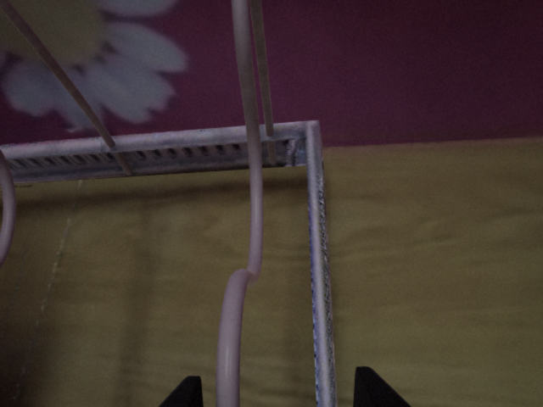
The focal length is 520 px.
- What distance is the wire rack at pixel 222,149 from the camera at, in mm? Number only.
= 328
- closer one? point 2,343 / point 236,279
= point 236,279
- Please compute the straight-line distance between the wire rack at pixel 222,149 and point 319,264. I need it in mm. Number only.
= 105
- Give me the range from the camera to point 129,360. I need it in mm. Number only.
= 320
